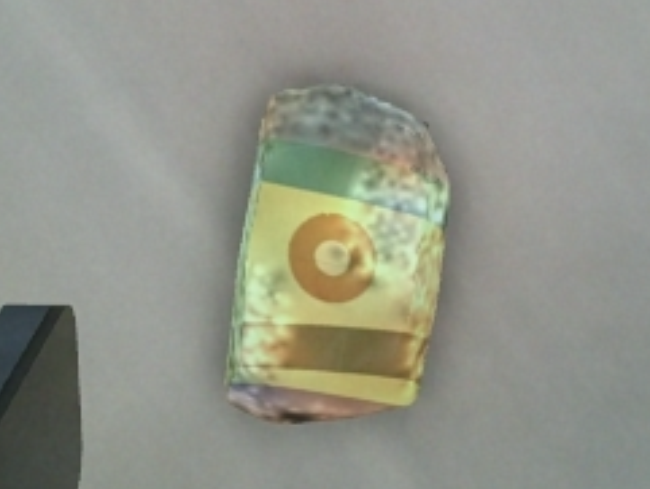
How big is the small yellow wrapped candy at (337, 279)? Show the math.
Physical size ≈ 6.3 cm
Edges: (317, 421), (364, 95)
Apparent size = √((364 − 317)² + (421 − 95)²) = 329 px
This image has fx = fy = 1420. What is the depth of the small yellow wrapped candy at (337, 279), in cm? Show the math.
Depth = focal length × physical size / apparent size = 1420 × 6.3 / 329 = 27.2 cm
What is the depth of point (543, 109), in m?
0.261
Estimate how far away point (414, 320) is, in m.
0.260
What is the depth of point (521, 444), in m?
0.275
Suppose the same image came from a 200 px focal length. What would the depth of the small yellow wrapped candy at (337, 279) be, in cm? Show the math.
Depth = focal length × physical size / apparent size = 200 × 6.3 / 329 = 3.8 cm
